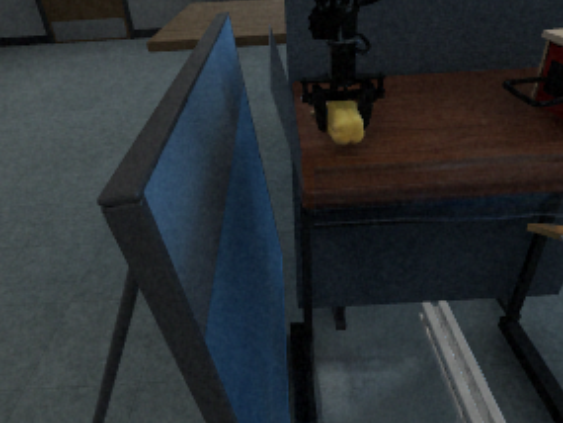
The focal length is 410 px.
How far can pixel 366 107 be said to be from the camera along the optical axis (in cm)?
49.1

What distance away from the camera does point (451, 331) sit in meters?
0.308

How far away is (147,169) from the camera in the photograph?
1.089 feet

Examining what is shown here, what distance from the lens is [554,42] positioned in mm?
567

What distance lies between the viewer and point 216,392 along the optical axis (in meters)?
0.442

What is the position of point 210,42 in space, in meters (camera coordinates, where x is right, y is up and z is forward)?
(-0.129, 0.302, 0.715)

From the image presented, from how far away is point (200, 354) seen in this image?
15.99 inches

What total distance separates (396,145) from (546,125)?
8.39 inches

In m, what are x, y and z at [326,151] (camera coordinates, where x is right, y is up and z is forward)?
(0.055, 0.079, 0.523)

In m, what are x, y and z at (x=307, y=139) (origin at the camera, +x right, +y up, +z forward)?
(0.032, 0.101, 0.555)

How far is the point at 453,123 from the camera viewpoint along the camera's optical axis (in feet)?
1.886

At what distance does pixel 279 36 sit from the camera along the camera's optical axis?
109.6 centimetres

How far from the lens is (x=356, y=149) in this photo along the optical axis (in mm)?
524

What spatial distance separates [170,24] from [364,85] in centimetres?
103.7
